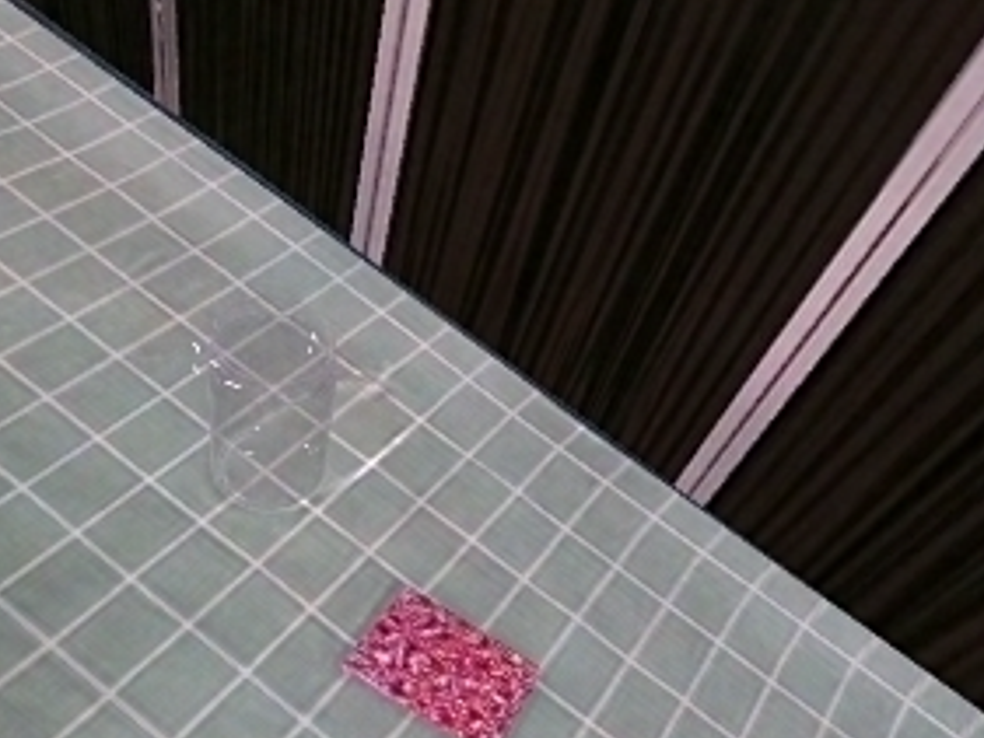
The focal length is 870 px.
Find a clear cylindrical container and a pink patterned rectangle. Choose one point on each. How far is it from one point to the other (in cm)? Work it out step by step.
Clear cylindrical container: at (253, 456), depth ≈ 44.3 cm
Pink patterned rectangle: at (474, 662), depth ≈ 47.4 cm
Gap across the image ≈ 15.6 cm
Depth gap = 47.4 − 44.3 = 3.1 cm
Distance = √(gap across the image² + depth gap²) = √(15.6² + 3.1²) = 15.9 cm
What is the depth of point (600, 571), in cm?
53.4
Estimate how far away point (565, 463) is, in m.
0.573
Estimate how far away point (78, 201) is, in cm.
57.6
